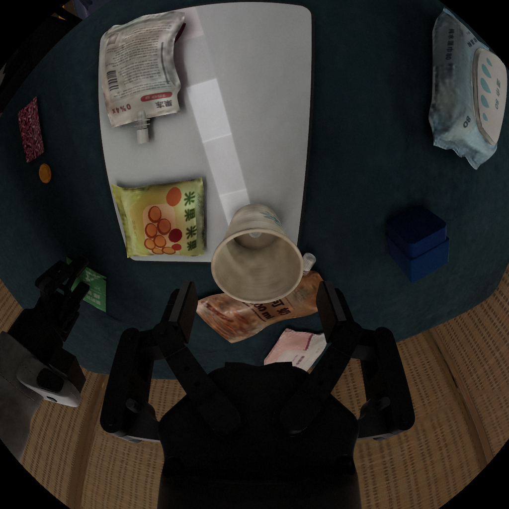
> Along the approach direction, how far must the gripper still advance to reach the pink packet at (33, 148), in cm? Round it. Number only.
11
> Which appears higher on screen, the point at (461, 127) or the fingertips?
the point at (461, 127)
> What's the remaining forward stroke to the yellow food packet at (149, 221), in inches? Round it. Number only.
3
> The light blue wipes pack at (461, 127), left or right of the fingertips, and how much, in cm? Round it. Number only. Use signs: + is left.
-21
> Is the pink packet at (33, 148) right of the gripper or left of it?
left
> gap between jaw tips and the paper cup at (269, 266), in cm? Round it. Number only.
7
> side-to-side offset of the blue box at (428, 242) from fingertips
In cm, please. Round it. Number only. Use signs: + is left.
-19
